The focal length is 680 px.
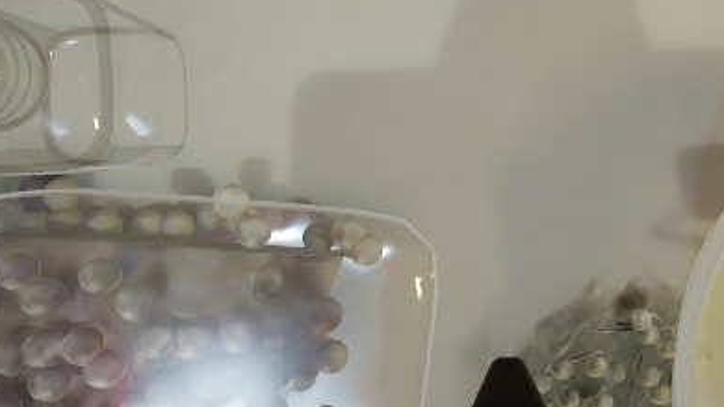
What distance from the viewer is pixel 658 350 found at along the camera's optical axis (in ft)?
0.494

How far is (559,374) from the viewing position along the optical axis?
150 millimetres

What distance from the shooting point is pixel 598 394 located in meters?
0.152

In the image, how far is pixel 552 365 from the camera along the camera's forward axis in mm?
152

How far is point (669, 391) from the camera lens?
0.150m

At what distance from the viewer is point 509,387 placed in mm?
93

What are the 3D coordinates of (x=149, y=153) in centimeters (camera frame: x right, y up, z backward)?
(-3.7, 0.9, -13.2)

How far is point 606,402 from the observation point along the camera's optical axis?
15.1cm

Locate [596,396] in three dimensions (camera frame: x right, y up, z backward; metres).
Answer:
(0.054, -0.045, -0.152)

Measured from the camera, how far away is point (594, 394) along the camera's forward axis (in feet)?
0.498

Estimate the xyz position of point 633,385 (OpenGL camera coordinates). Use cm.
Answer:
(6.3, -4.3, -15.1)

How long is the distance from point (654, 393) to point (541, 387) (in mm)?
27

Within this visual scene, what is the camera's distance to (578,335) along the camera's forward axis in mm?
153
